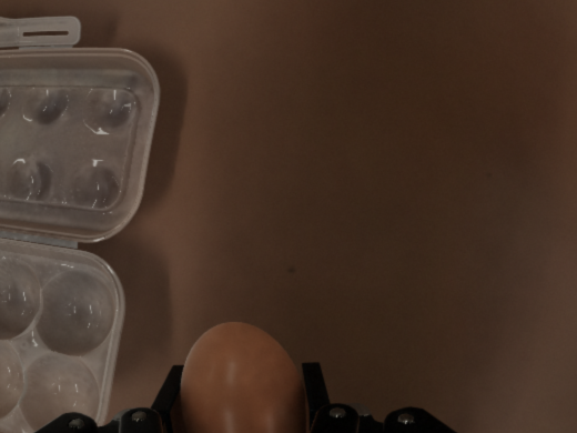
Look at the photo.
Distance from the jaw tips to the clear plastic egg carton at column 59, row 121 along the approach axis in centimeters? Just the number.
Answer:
9.5
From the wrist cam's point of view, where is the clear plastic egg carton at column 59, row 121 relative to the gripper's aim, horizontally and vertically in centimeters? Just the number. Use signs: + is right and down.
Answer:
[-11.9, -11.9]
